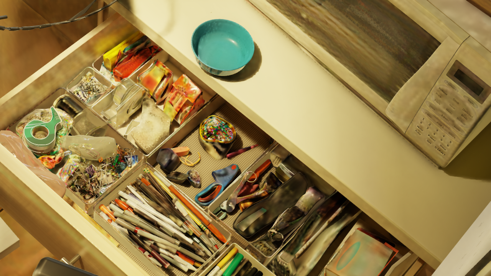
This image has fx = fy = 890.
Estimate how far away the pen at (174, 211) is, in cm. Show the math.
Actual size ≈ 19.2 cm
Edges: (141, 179), (211, 246)
Size in pixels = √((211 − 141)² + (246 − 179)²) = 97 px
Distance = focal length × actual size ÷ size in pixels = 890 × 19.2 ÷ 97 = 176.2 cm
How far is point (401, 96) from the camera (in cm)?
151.8
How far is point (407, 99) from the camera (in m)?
1.518
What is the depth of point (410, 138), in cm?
160.5
